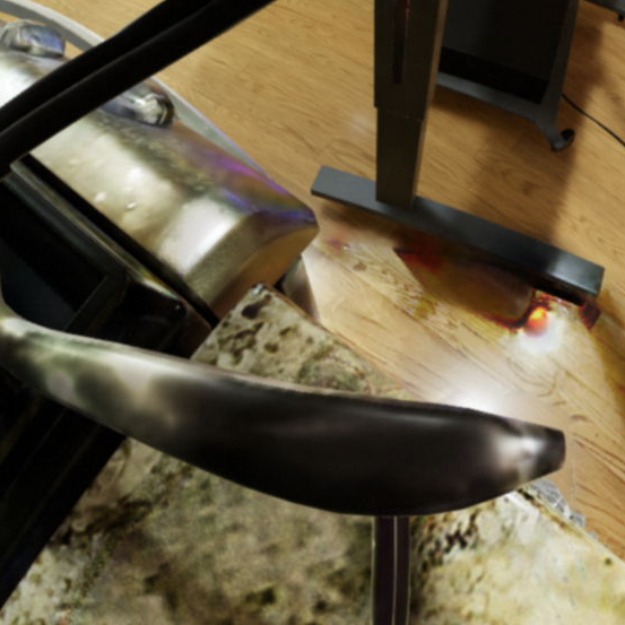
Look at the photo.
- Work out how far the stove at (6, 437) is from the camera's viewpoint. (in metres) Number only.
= 0.205
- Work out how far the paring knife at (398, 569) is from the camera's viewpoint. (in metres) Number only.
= 0.182
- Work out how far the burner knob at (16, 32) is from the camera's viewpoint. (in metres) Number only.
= 0.300
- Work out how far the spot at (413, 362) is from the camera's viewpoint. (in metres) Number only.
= 1.161
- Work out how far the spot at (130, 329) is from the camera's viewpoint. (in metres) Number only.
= 0.229
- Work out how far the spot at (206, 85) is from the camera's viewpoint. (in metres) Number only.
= 1.467
